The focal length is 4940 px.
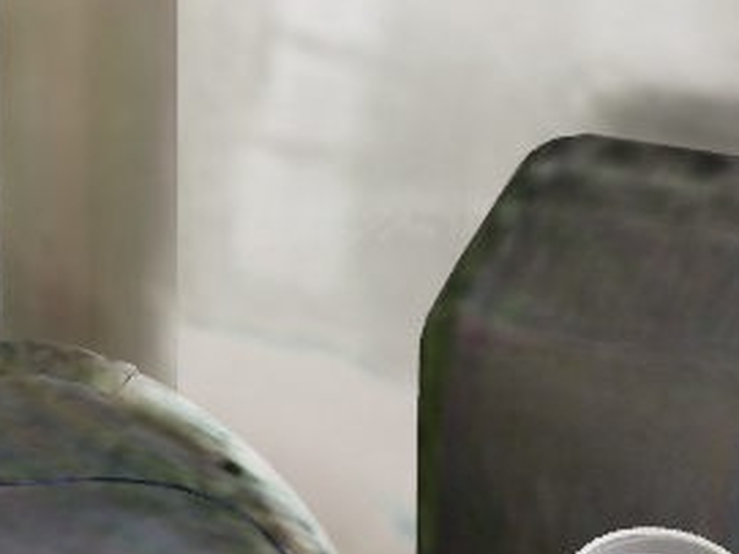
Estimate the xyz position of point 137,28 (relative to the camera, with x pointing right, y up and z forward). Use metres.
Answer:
(-0.172, 0.184, 3.676)

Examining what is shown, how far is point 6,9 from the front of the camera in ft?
12.153

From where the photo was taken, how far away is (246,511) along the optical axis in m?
3.538

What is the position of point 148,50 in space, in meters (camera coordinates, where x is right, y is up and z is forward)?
(-0.164, 0.168, 3.683)

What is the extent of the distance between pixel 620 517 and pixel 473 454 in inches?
4.22

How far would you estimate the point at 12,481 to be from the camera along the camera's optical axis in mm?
3538

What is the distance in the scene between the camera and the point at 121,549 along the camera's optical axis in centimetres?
348.3

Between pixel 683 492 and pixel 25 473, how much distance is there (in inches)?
21.17

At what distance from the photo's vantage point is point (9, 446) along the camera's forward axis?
11.704 ft

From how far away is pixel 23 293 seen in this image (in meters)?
3.846

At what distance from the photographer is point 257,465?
3590mm

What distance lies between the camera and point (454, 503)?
3.326 metres

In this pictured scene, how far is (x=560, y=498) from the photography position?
3.293 meters

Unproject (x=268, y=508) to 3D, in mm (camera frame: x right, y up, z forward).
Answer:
(-72, -166, 3545)
